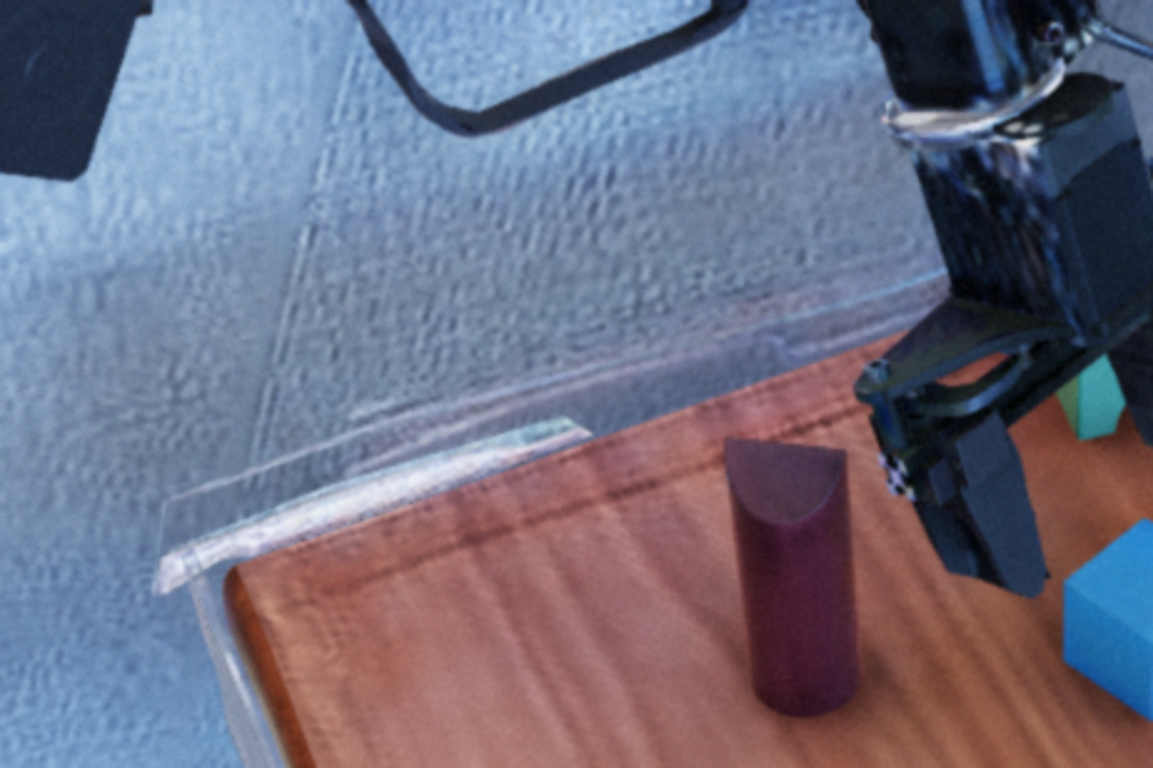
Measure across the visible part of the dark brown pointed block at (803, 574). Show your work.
Actual span ≈ 2.7 cm
Edges: (738, 579), (855, 571)
Span in the image = √((855 − 738)² + (579 − 571)²) = 117 px
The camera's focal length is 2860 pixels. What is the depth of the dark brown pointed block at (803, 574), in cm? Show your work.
Depth = focal length × actual span ÷ span in the image = 2860 × 2.7 ÷ 117 = 66.0 cm
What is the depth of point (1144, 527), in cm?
67.8
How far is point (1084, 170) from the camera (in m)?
0.586
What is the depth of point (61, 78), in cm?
36.2
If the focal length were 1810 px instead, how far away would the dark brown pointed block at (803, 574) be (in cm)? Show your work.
Depth = focal length × actual span ÷ span in the image = 1810 × 2.7 ÷ 117 = 41.8 cm
